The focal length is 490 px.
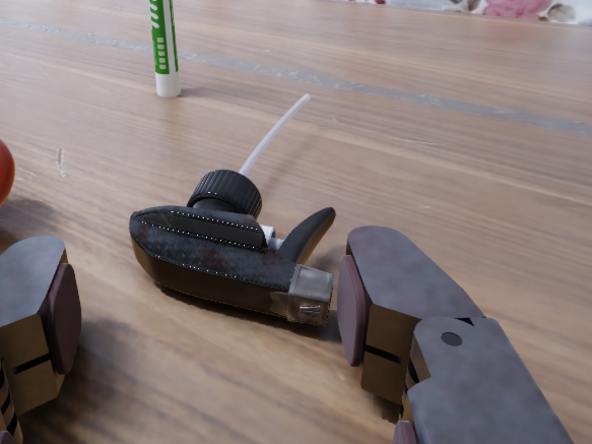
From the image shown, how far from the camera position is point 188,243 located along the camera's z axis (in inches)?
7.60

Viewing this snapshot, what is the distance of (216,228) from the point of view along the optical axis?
0.195 m

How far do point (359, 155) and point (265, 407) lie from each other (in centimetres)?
17.8

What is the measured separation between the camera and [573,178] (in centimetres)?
29.5

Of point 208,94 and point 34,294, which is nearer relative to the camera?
point 34,294

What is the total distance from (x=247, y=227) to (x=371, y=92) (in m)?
0.228

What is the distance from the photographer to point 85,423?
0.154 meters

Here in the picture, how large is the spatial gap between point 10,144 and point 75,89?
0.095 metres

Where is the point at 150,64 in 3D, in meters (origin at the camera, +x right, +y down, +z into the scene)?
(-0.132, -0.143, 0.421)

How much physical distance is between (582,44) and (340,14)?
234 mm

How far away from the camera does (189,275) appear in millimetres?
186

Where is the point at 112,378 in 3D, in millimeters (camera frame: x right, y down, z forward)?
(-65, 55, 168)

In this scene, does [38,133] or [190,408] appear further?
[38,133]

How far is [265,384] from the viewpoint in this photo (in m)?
0.173

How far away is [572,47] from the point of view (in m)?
0.482

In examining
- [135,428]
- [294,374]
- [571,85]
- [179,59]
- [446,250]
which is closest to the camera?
[135,428]

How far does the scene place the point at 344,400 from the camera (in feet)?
0.561

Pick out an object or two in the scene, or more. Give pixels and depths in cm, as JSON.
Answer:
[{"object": "black spray nozzle", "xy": [259, 266], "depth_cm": 18.6}]
